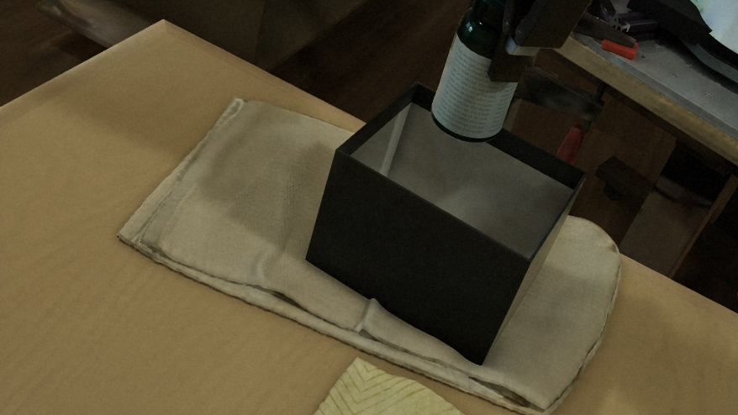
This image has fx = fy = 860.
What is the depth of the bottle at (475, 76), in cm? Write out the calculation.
Actual span ≈ 5.0 cm
Edges: (444, 66), (515, 89)
Apparent span = √((515 − 444)² + (89 − 66)²) = 75 px
Depth = focal length × actual span ÷ apparent span = 860 × 5.0 ÷ 75 = 57.3 cm
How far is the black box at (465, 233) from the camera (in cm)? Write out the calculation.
Actual span ≈ 16.0 cm
Edges: (332, 161), (538, 272)
Apparent span = √((538 − 332)² + (272 − 161)²) = 234 px
Depth = focal length × actual span ÷ apparent span = 860 × 16.0 ÷ 234 = 58.8 cm
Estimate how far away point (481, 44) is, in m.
0.547
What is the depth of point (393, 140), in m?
0.696
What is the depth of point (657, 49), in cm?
97.5
